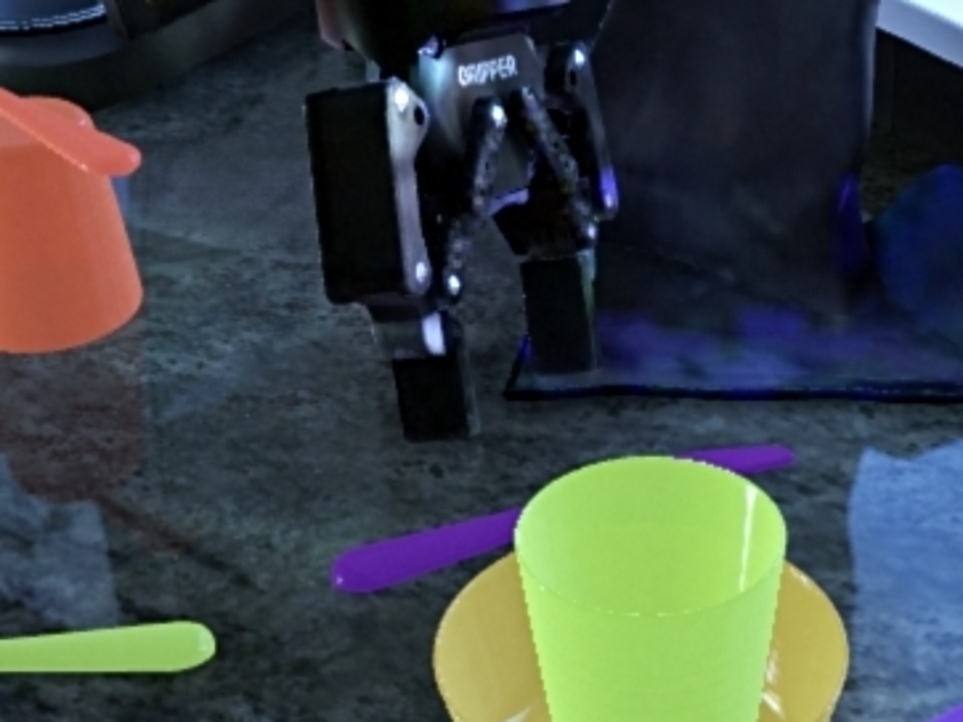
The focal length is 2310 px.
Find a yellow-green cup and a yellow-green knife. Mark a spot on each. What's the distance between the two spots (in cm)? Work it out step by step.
Yellow-green cup: at (638, 564), depth ≈ 69.7 cm
Yellow-green knife: at (160, 654), depth ≈ 74.4 cm
Difference across the image ≈ 15.5 cm
Depth difference = 74.4 - 69.7 = 4.7 cm
Distance = √(difference across the image² + depth difference²) = √(15.5² + 4.7²) = 16.2 cm
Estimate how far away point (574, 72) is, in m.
0.731
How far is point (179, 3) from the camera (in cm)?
113.2
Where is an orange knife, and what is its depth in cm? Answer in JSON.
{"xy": [80, 152], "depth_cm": 87.3}
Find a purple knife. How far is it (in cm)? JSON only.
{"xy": [431, 550], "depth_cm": 78.4}
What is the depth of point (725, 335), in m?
0.892
